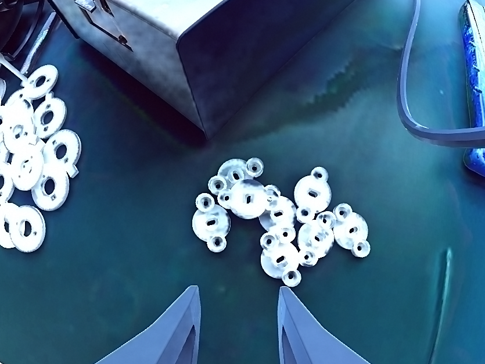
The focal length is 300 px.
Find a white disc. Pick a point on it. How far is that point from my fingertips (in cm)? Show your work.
Where the fingertips would meet: pixel (239, 298), depth ≈ 11.0 cm
White disc: pixel (222, 228), depth ≈ 14.3 cm
Forward = object depth - fingertip depth = 14.3 - 11.0 = 3.3 cm
Right of the fingertips ≈ -0.8 cm
Down from the fingertips ≈ -2.5 cm
Total distance = sqrt(forward^2 + right^2 + down^2) = sqrt(3.3^2 + (-0.8)^2 + (-2.5)^2) = 4.2 cm
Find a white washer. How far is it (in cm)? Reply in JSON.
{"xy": [4, 238], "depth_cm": 14.1}
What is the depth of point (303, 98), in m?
0.154
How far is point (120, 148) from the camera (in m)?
0.151
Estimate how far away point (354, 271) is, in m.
0.142
